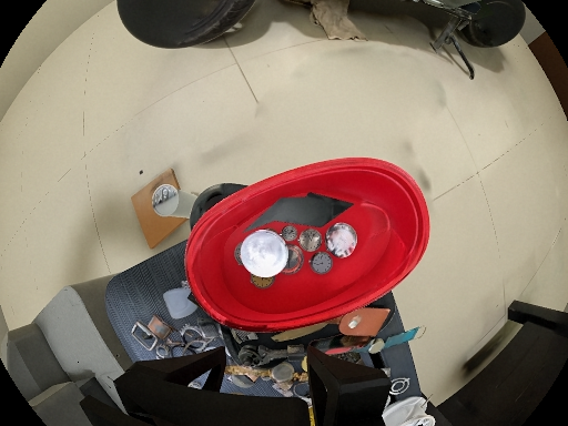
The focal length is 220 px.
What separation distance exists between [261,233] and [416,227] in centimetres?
14.9

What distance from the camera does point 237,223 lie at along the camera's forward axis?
22.4cm

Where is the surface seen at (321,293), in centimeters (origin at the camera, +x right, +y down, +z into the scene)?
(4.0, 8.6, 22.1)

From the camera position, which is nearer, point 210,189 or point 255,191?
point 255,191

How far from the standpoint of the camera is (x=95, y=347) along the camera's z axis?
24.8cm

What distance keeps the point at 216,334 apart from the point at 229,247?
114mm

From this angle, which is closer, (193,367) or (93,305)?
(193,367)

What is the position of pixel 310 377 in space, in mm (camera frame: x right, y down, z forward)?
(16, 99, 105)

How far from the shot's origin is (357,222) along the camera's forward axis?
8.91 inches

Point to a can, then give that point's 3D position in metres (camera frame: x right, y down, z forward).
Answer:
(169, 200), at (-0.218, -0.024, 0.378)

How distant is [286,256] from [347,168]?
0.318 feet

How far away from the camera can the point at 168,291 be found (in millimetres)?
240

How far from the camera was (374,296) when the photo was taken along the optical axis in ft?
0.550

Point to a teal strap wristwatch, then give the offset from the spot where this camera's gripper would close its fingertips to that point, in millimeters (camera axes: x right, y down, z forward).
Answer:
[378, 346], offset (135, 77, 102)

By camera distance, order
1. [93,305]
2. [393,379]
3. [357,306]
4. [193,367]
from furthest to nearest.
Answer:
[93,305]
[393,379]
[357,306]
[193,367]

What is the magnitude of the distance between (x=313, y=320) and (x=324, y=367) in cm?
9.2

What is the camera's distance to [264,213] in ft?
0.737

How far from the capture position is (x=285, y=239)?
0.215 meters

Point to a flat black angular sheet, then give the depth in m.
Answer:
(318,206), 0.225 m

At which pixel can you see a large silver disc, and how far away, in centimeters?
[272, 255], 20.2 centimeters

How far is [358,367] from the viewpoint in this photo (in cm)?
6.9
